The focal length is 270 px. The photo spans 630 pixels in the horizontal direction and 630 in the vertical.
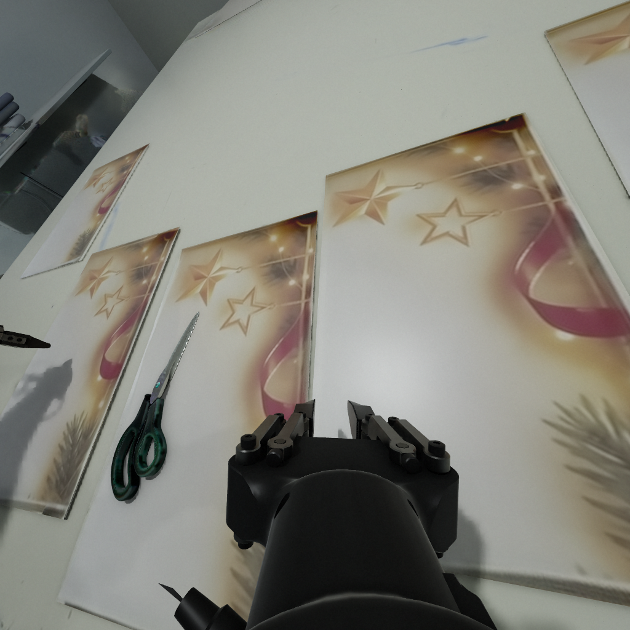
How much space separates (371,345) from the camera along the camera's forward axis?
0.29 metres

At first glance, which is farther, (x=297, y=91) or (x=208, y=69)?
(x=208, y=69)

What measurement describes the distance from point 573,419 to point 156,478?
0.41m

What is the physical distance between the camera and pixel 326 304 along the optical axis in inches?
13.18

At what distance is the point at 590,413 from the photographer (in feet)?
0.66

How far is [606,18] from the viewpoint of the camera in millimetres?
383

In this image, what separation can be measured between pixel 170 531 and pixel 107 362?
28.8 centimetres

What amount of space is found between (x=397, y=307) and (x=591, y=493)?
0.20 m

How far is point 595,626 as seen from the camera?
16.0cm

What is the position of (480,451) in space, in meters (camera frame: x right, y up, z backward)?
(0.133, -0.109, -0.215)

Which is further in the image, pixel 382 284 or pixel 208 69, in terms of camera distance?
pixel 208 69

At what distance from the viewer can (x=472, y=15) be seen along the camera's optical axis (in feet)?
1.72

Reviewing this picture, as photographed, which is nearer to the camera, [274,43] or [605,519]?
[605,519]

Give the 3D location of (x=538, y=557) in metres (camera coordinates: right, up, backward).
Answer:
(0.148, -0.162, -0.179)

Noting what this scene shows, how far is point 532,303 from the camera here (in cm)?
25.0

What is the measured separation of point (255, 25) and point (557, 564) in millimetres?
1681

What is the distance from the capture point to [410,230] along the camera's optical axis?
34.0 centimetres
